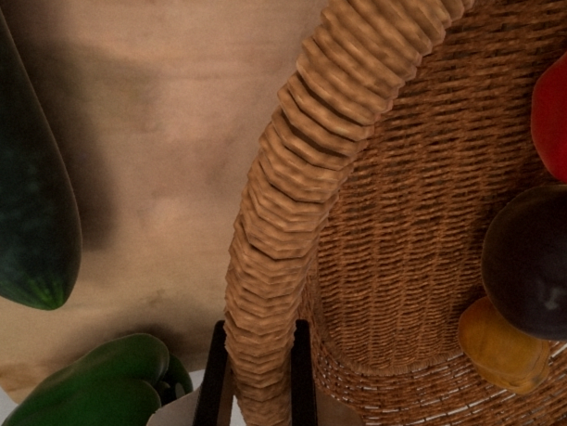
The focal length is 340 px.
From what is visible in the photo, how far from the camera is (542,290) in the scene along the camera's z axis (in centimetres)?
15.2

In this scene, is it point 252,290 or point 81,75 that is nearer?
point 252,290

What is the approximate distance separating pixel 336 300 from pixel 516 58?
158 millimetres

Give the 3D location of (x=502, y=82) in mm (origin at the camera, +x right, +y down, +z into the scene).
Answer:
(103, -61, 156)

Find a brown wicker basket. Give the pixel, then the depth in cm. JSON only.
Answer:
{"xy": [369, 49], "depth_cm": 5.2}

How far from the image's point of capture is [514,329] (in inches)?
8.25

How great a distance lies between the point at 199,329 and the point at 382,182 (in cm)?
14.0

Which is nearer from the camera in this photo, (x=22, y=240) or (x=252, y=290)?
(x=252, y=290)

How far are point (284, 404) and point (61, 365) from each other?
6.09 inches

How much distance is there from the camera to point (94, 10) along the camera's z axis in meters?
0.111

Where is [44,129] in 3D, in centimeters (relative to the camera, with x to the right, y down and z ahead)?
(-7.6, -2.6, 10.7)

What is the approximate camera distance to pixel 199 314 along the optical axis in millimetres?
201

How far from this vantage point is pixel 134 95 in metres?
0.127

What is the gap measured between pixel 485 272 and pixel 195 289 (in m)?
0.160

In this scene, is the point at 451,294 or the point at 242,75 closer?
the point at 242,75

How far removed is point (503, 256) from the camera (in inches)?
6.50

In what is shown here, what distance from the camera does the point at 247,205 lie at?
0.070 meters

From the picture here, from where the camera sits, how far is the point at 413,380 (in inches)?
11.15
